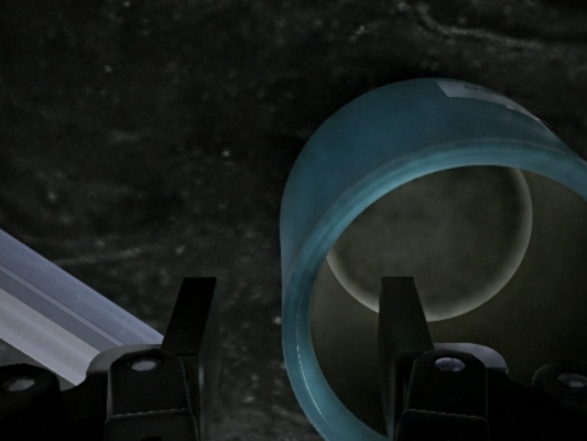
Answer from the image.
What distance separates the surface at <238, 325> from the camera (m)?
Answer:
0.270
closer one? the surface at <6, 420> / the surface at <322, 38>
Answer:
surface at <6, 420>
Give me the range from the camera to the surface at <133, 410>. Measure in m.
Answer:
0.120
What's the camera's distance to the surface at <282, 34> (m)?
Answer:
0.242
